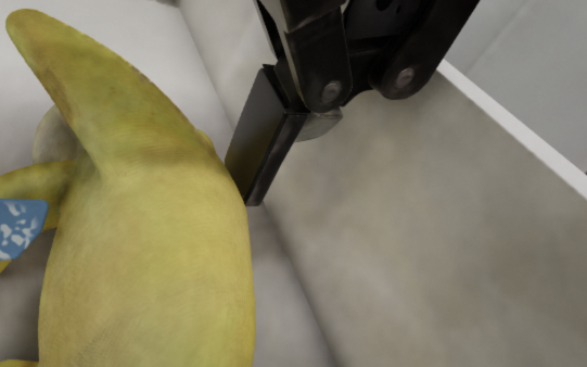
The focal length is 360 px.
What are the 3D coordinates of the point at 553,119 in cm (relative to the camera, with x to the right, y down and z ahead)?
(18.8, -4.6, 31.0)

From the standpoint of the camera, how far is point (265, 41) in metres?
0.18

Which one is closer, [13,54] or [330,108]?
[330,108]

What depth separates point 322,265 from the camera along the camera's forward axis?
139 millimetres

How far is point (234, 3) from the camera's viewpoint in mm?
210

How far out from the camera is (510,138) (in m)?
0.09

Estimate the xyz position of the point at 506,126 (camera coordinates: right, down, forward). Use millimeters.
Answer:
(46, -13, 92)

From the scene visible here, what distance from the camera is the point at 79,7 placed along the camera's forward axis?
0.23 meters

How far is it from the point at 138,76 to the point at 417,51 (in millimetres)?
70

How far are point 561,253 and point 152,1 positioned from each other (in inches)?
12.48

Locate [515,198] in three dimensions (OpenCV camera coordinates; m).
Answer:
(0.047, 0.004, 0.088)

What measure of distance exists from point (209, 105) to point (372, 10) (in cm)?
15.5

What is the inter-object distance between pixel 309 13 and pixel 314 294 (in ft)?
0.35

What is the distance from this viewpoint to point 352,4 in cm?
7.5

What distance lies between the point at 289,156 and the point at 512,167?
0.288 feet

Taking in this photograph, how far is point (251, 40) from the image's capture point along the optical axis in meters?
0.19

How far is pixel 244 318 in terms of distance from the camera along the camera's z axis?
7.3cm

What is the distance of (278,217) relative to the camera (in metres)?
0.17

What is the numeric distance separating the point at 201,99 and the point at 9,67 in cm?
10.1
